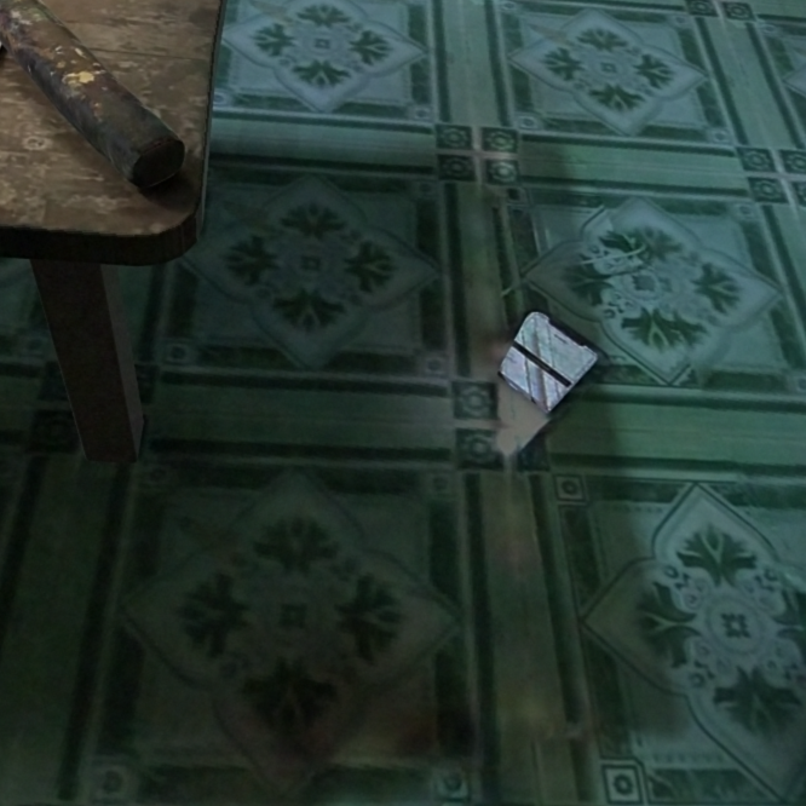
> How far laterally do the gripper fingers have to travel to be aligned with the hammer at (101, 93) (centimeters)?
left by 14.9 centimeters
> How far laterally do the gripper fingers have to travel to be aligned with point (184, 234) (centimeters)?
left by 10.7 centimeters
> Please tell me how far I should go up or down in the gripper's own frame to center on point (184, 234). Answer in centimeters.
down by 3.2 centimeters
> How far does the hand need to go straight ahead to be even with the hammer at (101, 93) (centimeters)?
around 36.1 centimeters
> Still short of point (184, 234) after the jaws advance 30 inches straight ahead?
no
